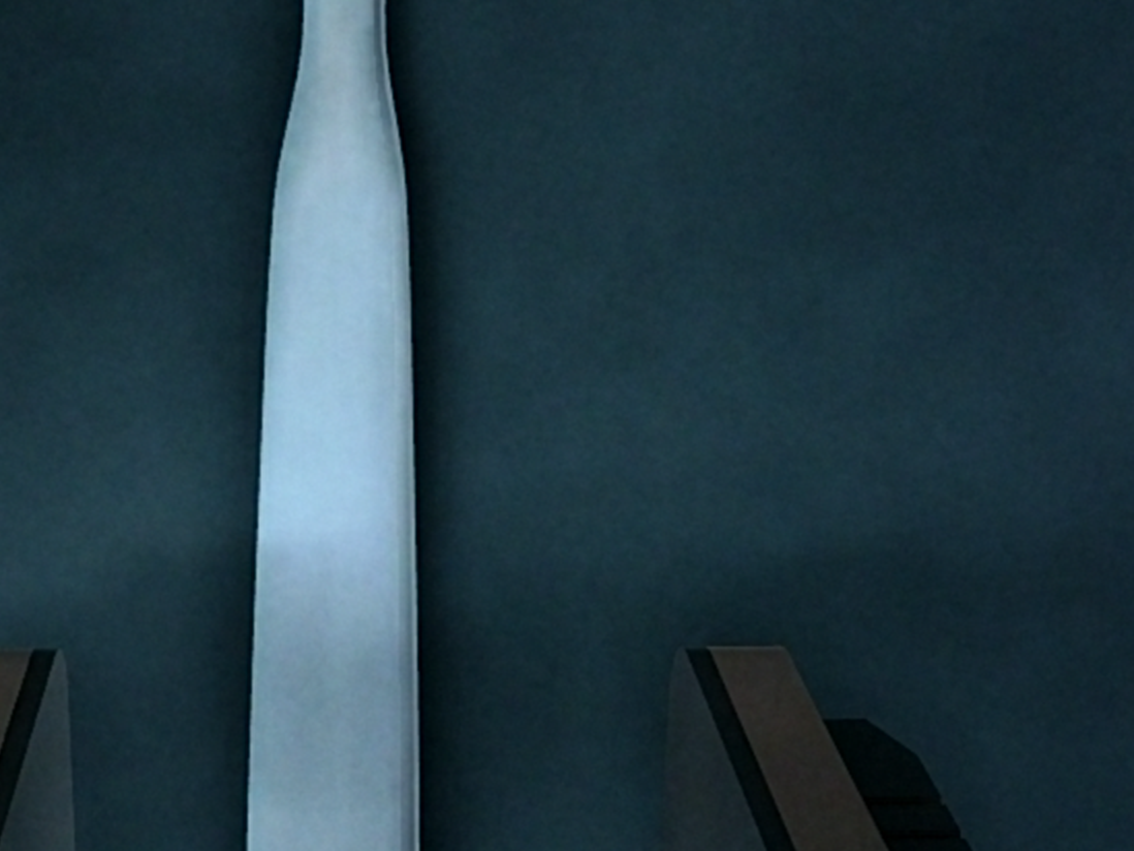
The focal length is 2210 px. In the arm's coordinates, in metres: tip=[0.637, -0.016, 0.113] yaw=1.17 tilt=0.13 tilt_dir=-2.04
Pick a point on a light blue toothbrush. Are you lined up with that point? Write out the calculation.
Light blue toothbrush: pixel (331, 763)
Where the gripper would land: (402, 662)
Gap right in the picture ~ -0.005 m
Gap up in the picture ~ -0.009 m
Picture right, in the arm's axes = (cos(yaw), sin(yaw)) = (cos(1.17), sin(1.17)) = (0.390, 0.921)
Picture up, in the arm's axes = (-sin(yaw), cos(yaw)) = (-0.921, 0.390)
Move = gap right * picture right + gap up * picture up = -0.005 * (0.390, 0.921) + (-0.009) * (-0.921, 0.390) = (0.006, -0.008) m
Target = tip + move = (0.637, -0.016) + (0.006, -0.008) = (0.643, -0.024) m
Distance to move = sqrt(0.006**2 + (-0.008)**2) = 0.010 m
Lined up (within 0.02 m)? 0.010 < 0.02, so yes
